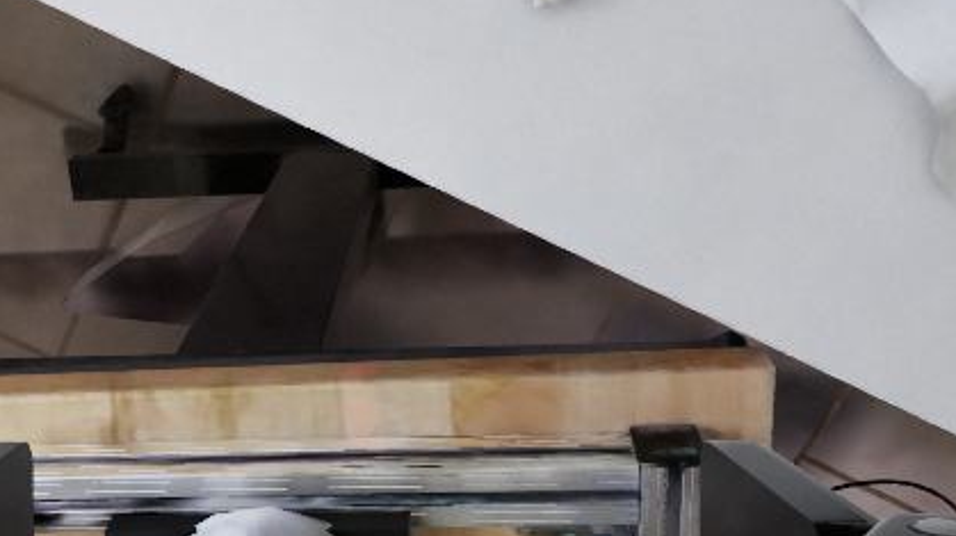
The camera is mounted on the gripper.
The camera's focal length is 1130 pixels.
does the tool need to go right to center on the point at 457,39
yes
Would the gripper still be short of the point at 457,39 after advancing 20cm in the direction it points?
yes
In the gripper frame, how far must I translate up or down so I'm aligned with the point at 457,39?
The TCP, moving up or down in the tool frame to center on the point at 457,39, needs to go 10.5cm up.
